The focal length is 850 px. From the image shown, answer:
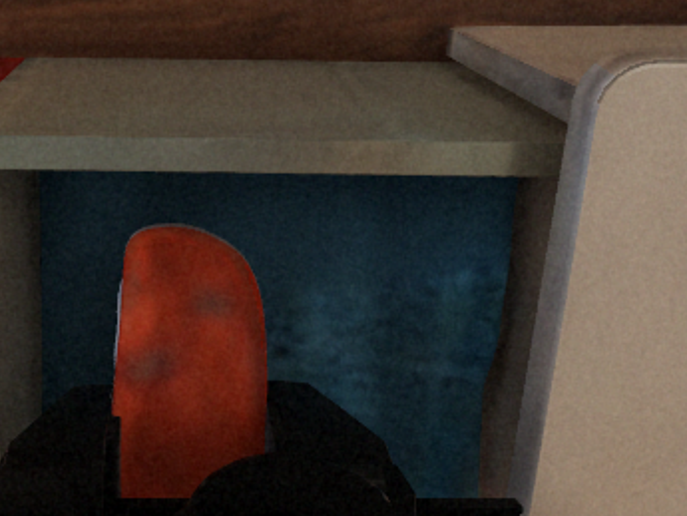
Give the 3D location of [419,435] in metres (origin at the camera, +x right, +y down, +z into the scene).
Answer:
(0.016, 0.041, 0.205)

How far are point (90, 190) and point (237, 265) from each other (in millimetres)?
54

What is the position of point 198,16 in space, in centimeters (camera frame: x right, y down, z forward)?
(-3.8, -6.3, 21.6)

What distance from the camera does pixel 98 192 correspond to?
0.623ft

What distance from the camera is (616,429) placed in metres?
0.16

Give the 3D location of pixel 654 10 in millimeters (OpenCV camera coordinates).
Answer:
(78, -64, 238)

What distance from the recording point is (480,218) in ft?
0.62

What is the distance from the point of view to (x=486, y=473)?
20.5 cm

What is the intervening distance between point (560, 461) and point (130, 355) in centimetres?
7.7

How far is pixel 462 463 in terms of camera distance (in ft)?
0.68

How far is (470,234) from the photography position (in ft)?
0.62

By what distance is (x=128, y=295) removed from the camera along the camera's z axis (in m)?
0.14

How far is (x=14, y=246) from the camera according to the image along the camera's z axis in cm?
16.9

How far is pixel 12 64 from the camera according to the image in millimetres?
199

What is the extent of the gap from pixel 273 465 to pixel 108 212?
100mm
